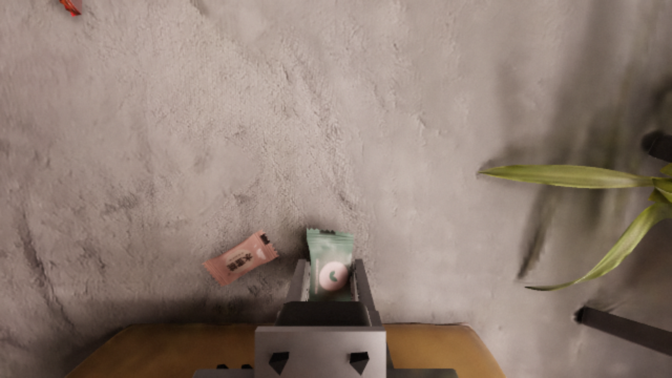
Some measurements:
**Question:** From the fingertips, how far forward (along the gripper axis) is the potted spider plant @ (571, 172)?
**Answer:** Still 1.0 centimetres.

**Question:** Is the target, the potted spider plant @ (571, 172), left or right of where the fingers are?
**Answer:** Right, judging by the image.

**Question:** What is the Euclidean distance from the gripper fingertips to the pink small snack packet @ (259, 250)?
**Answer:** Something like 5.5 centimetres.

